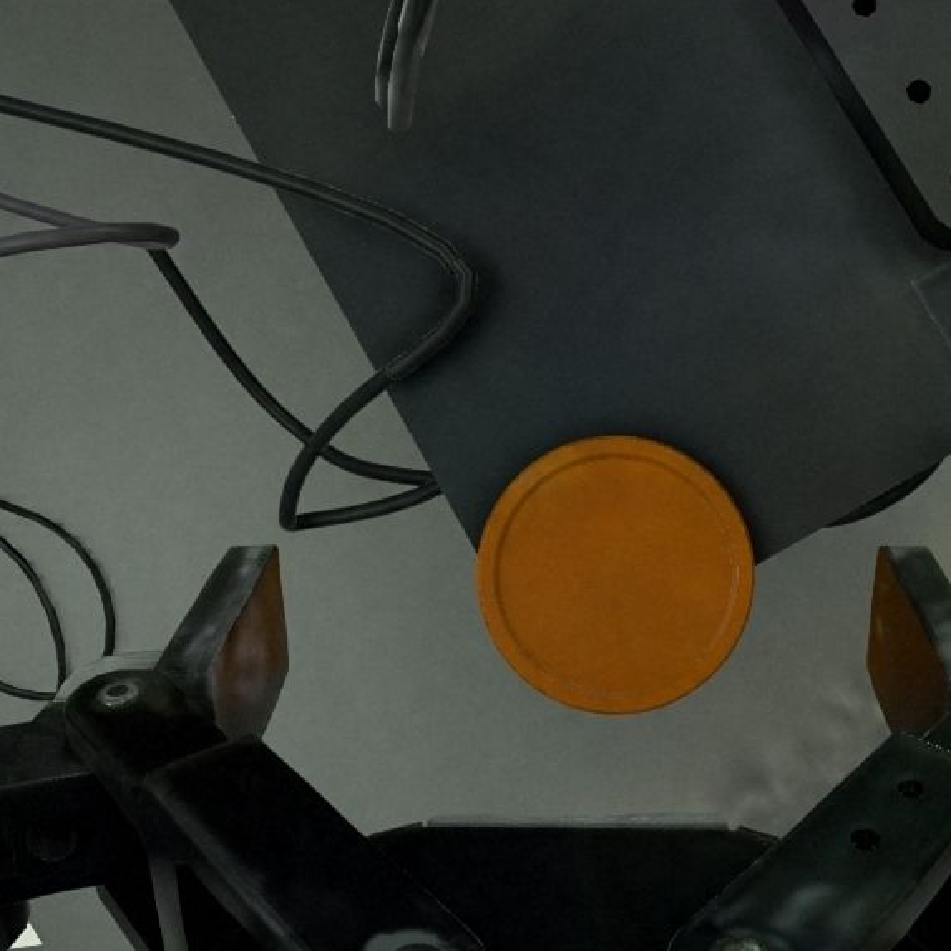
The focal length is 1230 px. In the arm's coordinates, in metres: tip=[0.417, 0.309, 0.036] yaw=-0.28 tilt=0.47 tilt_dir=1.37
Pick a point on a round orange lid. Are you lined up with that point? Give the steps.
Round orange lid: at (644, 535)
Where the gripper would land: (591, 566)
Offset right in the image ≈ 0.012 m
Offset up in the image ≈ 0.008 m
Image right, in the arm's axes = (cos(yaw), sin(yaw)) = (cos(-0.28), sin(-0.28)) = (0.961, -0.276)
Image up, in the arm's axes = (-sin(yaw), cos(yaw)) = (0.276, 0.961)
Move = offset right · image right + offset up · image up = 0.012 · (0.961, -0.276) + 0.008 · (0.276, 0.961) = (0.014, 0.004) m
Goal = tip + move = (0.417, 0.309) + (0.014, 0.004) = (0.431, 0.313) m
Distance to move = √(0.014² + 0.004²) = 0.015 m
Lined up (within 0.02 m)? 0.015 < 0.02, so yes
